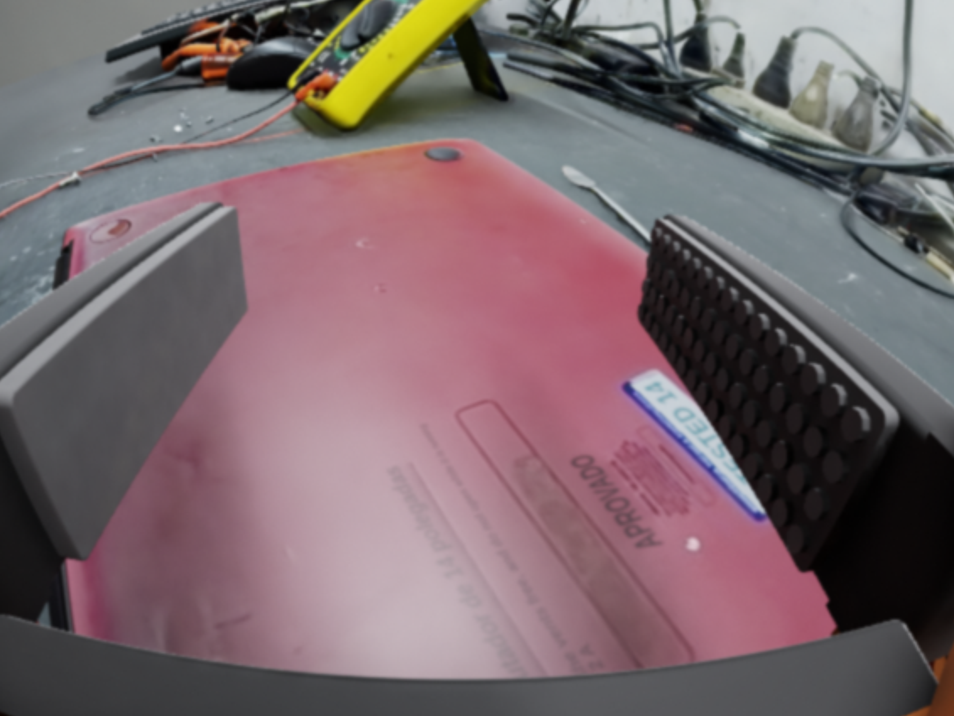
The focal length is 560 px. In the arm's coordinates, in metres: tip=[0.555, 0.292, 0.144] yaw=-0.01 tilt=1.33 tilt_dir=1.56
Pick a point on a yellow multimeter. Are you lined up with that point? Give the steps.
Yellow multimeter: pixel (406, 12)
Where the gripper would land if lowered straight down: (437, 405)
Error right in the picture ~ -0.022 m
Error up in the picture ~ 0.285 m
Picture right, in the arm's axes = (cos(yaw), sin(yaw)) = (cos(-0.01), sin(-0.01)) = (1.000, -0.010)
Picture up, in the arm's axes = (-sin(yaw), cos(yaw)) = (0.010, 1.000)
Move = error right * picture right + error up * picture up = -0.022 * (1.000, -0.010) + 0.285 * (0.010, 1.000) = (-0.019, 0.285) m
Goal = tip + move = (0.555, 0.292) + (-0.019, 0.285) = (0.536, 0.577) m
Distance to move = sqrt((-0.019)**2 + 0.285**2) = 0.286 m
Lined up (within 0.02 m)? 0.286 >= 0.02, so no
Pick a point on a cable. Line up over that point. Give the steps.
Cable: pixel (867, 161)
Where the gripper would land if lowered straight down: (437, 405)
Error right in the picture ~ 0.294 m
Error up in the picture ~ 0.214 m
Picture right, in the arm's axes = (cos(yaw), sin(yaw)) = (cos(-0.01), sin(-0.01)) = (1.000, -0.010)
Picture up, in the arm's axes = (-sin(yaw), cos(yaw)) = (0.010, 1.000)
Move = error right * picture right + error up * picture up = 0.294 * (1.000, -0.010) + 0.214 * (0.010, 1.000) = (0.296, 0.211) m
Goal = tip + move = (0.555, 0.292) + (0.296, 0.211) = (0.851, 0.503) m
Distance to move = sqrt(0.296**2 + 0.211**2) = 0.364 m
Lined up before moving (within 0.02 m)? 0.364 >= 0.02, so no
